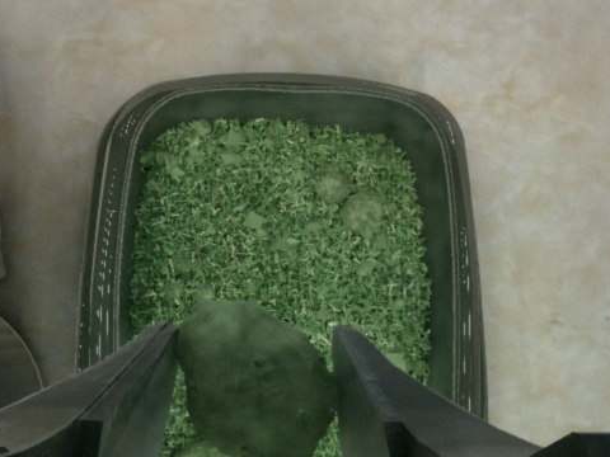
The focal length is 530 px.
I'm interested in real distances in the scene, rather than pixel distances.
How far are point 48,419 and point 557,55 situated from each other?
517 mm

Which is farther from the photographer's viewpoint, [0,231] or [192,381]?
[0,231]

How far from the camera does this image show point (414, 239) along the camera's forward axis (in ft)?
1.381

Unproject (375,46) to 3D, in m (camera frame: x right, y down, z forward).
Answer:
(0.061, -0.157, 0.461)

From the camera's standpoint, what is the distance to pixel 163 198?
400 mm

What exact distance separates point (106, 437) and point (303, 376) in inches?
2.37

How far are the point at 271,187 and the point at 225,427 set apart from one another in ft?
0.964

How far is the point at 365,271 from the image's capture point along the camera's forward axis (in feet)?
1.343

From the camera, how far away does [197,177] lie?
41.2 cm

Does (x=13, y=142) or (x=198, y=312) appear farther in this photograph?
(x=13, y=142)

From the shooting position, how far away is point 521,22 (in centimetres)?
48.3

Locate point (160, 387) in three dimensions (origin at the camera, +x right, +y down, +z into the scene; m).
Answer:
(-0.033, 0.037, 0.122)

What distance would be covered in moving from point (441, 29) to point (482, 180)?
139 millimetres

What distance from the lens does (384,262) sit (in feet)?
1.378

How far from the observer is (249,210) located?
1.341 feet

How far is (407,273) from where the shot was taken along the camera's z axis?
16.19 inches

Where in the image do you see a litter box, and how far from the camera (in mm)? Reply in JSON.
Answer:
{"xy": [101, 321], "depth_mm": 312}

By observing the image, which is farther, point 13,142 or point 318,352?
point 13,142
